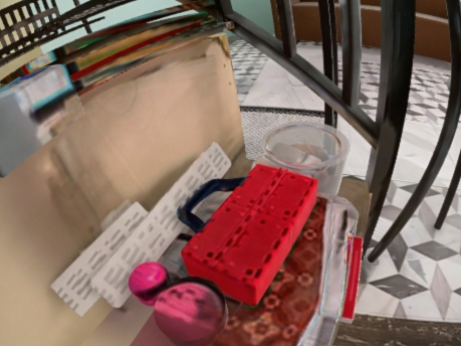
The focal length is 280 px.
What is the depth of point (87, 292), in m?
0.305
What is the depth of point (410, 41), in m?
0.238
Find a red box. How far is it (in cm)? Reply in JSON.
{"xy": [250, 218], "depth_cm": 33.3}
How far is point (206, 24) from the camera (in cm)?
32.7
